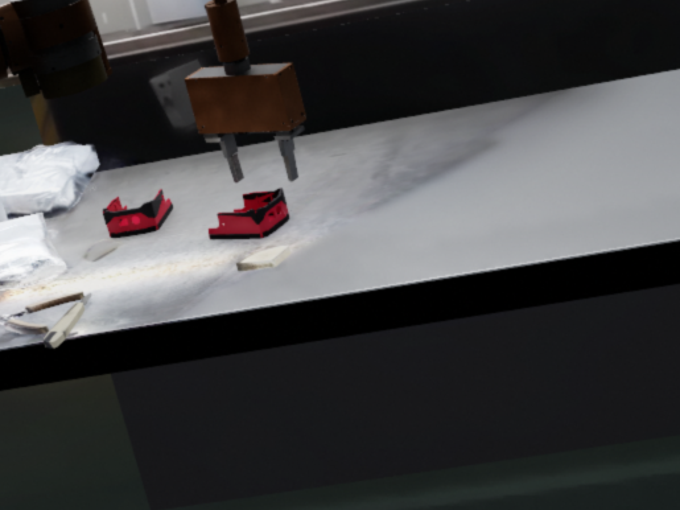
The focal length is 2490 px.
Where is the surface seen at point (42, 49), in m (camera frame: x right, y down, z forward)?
(-0.322, -0.223, 2.705)

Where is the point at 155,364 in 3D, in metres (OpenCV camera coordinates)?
(-0.244, 0.143, 3.294)

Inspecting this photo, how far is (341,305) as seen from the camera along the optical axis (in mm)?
3217

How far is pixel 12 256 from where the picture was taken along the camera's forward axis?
11.752ft

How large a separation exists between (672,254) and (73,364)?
808mm

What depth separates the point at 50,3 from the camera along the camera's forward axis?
268.7cm

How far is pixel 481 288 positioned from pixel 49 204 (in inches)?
34.71

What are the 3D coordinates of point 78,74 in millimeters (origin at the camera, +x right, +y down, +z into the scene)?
(-284, -196, 2711)

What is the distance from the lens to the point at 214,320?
10.679 feet

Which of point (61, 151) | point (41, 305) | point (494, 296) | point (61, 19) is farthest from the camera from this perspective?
point (61, 151)

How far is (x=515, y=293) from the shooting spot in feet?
10.40

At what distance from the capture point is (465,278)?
3174 mm

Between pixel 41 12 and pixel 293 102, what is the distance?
0.75m

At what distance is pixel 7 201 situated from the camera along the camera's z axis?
3.81m

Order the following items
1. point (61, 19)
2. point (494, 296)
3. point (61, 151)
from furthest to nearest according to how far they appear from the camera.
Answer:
point (61, 151), point (494, 296), point (61, 19)

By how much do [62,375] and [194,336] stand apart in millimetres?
194

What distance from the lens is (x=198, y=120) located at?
3465mm

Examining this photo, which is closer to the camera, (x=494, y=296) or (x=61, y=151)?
(x=494, y=296)

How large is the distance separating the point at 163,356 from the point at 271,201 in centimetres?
32.4

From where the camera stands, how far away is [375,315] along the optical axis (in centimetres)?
321.4

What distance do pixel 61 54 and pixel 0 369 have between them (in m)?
0.75
